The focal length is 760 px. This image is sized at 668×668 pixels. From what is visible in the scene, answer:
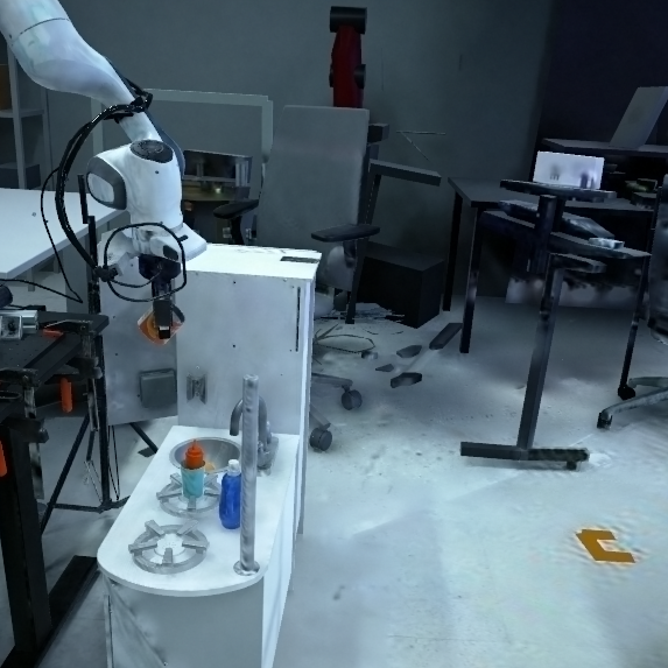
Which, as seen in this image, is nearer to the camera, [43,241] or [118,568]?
[118,568]

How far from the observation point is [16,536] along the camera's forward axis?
60.94 inches

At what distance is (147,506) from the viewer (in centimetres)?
146.9

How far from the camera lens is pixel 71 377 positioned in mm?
1600

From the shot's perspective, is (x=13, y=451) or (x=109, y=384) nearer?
(x=13, y=451)

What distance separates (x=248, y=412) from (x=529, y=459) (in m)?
1.65

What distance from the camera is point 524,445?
260.3 cm

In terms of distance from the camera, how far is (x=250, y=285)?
1.67 meters

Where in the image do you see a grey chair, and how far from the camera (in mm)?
(323, 215), 2758 mm

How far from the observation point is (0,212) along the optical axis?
2569mm

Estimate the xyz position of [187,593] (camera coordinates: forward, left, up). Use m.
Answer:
(1.245, 0.241, -0.427)

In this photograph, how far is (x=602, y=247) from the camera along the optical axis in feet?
7.51

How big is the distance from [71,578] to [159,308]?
919 mm

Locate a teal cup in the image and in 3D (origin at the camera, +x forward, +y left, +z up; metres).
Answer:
[192,485], at (1.466, 0.272, -0.293)

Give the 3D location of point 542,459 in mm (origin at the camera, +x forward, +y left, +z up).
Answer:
(2607, -717, -433)

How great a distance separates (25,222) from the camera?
2451mm

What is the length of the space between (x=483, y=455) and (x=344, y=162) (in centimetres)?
111.6

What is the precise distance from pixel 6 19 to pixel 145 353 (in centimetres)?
89.5

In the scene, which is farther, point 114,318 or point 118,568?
point 114,318
